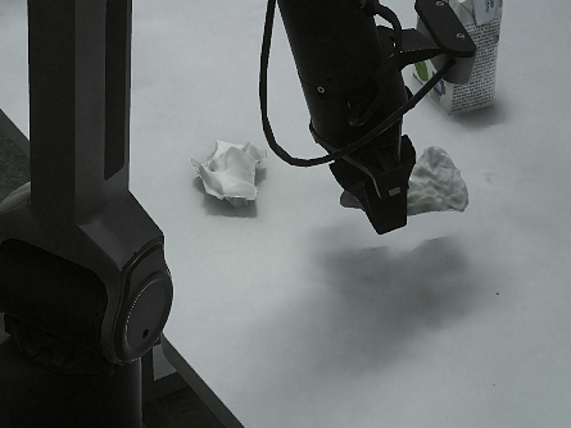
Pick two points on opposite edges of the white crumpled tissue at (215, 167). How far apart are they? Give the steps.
Physical size ≈ 4.9 cm
Edges: (191, 161), (255, 177)
Apparent size = √((255 - 191)² + (177 - 161)²) = 66 px
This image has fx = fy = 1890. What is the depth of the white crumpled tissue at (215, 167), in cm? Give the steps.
Distance from the camera = focal length · physical size / apparent size = 1890 · 4.9 / 66 = 140.3 cm
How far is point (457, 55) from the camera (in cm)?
121.7
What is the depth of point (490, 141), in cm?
145.3
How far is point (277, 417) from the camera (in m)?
1.21
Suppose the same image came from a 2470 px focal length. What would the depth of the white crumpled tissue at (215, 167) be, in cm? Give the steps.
Distance from the camera = focal length · physical size / apparent size = 2470 · 4.9 / 66 = 183.4 cm
